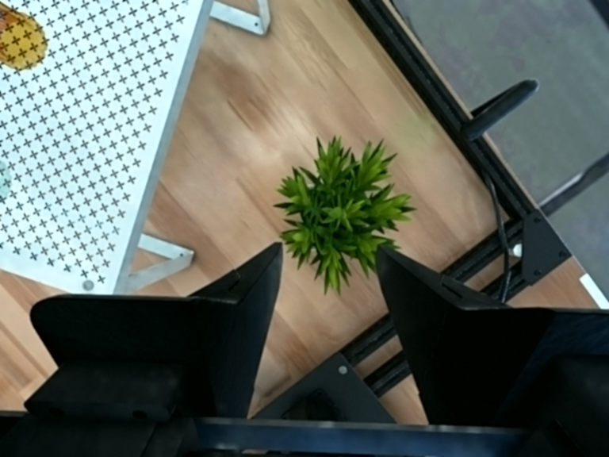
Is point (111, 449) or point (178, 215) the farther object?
point (178, 215)

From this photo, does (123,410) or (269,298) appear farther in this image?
(269,298)

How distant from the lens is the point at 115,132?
17.2 cm

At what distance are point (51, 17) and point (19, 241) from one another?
16.0 centimetres

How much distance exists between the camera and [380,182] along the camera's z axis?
309 mm

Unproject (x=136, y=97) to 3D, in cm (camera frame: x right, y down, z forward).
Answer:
(-11.9, -9.3, 17.1)

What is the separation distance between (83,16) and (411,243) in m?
0.37

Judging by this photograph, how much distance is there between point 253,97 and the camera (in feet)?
0.99

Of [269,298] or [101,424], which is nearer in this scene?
[101,424]

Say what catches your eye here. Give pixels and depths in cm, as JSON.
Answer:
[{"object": "green potted plant", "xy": [323, 229], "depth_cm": 23.3}, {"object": "white perforated metal shelf", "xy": [120, 265], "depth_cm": 17.9}]

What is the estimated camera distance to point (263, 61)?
0.982 feet

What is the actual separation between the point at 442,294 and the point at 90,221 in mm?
226

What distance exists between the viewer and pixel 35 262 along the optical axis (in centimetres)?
17.9

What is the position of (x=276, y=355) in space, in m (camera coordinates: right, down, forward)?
(-0.038, 0.172, 0.325)

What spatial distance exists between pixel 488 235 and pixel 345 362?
0.808ft

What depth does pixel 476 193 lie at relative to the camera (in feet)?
1.02

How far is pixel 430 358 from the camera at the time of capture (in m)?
0.07

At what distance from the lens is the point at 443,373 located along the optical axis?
65 millimetres
